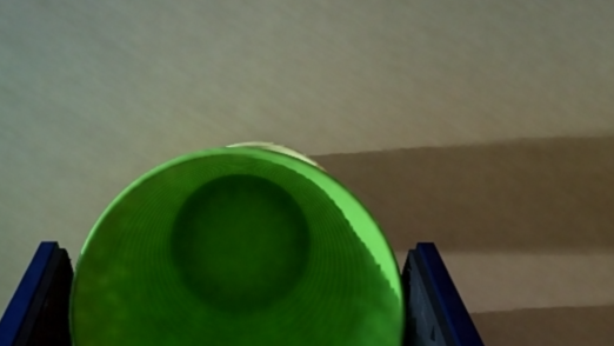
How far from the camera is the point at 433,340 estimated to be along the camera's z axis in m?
0.101

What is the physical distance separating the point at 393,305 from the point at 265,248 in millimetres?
85

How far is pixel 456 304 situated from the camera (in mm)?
103

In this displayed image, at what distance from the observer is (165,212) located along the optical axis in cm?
15.7

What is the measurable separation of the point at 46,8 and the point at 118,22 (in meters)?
0.043

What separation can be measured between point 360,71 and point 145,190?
0.192 m

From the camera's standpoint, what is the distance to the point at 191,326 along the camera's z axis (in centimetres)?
16.3

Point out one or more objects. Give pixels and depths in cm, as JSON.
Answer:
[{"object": "green plastic cup", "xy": [239, 331], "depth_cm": 17.2}]

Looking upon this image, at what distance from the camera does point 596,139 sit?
0.300 metres

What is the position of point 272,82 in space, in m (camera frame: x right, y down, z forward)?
(-0.022, -0.052, 0.274)

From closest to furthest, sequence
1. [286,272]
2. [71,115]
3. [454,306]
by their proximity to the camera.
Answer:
[454,306] → [286,272] → [71,115]

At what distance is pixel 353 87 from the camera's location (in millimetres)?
280

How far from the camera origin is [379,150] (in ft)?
0.934

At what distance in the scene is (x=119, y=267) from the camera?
128 mm

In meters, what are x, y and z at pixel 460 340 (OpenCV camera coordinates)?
(0.028, 0.031, 0.096)

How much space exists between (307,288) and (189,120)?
136mm

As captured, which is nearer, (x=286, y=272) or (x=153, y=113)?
(x=286, y=272)

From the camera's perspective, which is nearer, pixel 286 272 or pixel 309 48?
pixel 286 272
